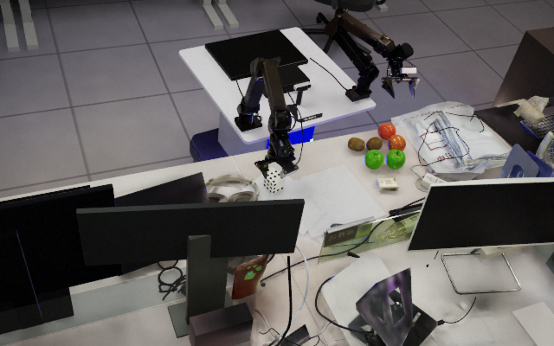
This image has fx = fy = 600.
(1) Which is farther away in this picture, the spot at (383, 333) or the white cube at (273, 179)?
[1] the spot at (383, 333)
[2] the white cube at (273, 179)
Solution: [2]
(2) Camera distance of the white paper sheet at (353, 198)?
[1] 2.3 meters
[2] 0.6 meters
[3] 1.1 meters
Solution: [1]
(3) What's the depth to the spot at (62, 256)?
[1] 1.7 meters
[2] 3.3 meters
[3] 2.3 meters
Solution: [1]
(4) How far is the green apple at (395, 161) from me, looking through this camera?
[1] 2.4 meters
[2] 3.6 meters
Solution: [1]
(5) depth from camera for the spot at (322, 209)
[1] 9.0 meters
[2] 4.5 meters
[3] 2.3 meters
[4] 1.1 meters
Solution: [3]
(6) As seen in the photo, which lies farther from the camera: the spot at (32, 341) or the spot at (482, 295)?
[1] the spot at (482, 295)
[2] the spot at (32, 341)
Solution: [1]
